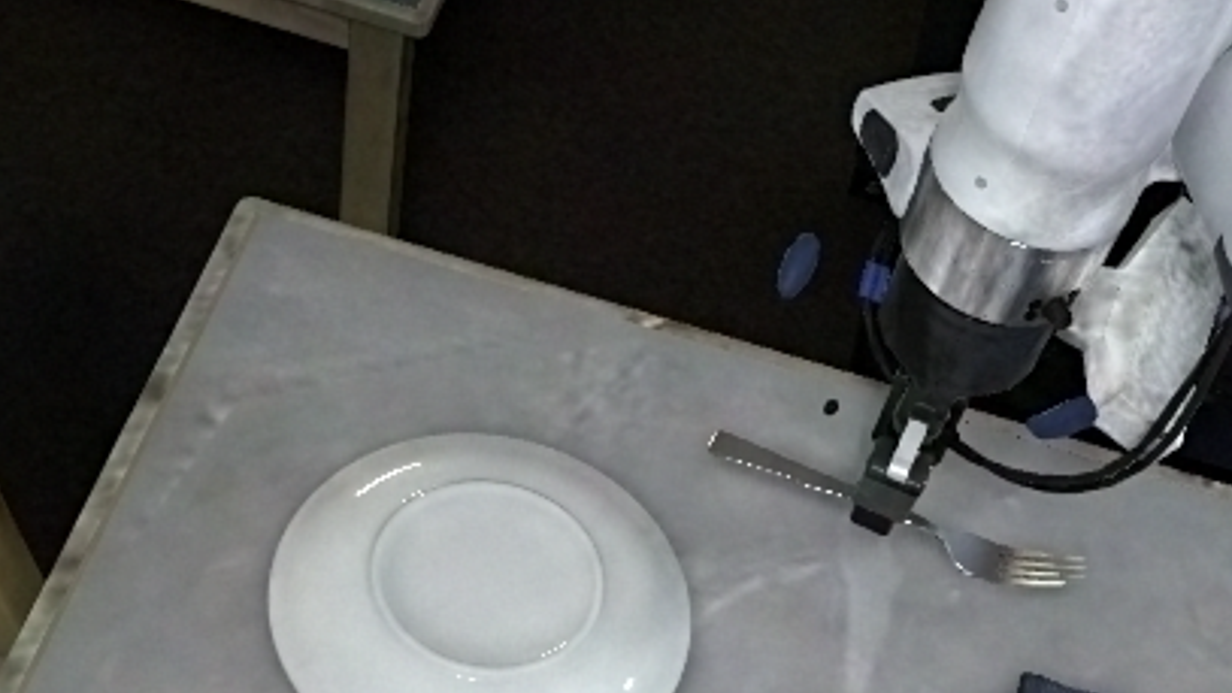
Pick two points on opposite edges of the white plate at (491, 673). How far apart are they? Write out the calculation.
Actual span ≈ 19.4 cm
Opposite edges: (269, 611), (690, 611)
Span in pixels = 690 - 269 = 421 px
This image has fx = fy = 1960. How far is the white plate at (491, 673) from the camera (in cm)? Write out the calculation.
Depth = focal length * actual span / span in pixels = 1960 * 19.4 / 421 = 90.3 cm
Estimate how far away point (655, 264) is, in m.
2.096
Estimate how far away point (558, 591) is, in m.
0.902
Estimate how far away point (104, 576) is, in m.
0.885
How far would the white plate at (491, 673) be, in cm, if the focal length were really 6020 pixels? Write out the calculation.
Depth = focal length * actual span / span in pixels = 6020 * 19.4 / 421 = 277.4 cm
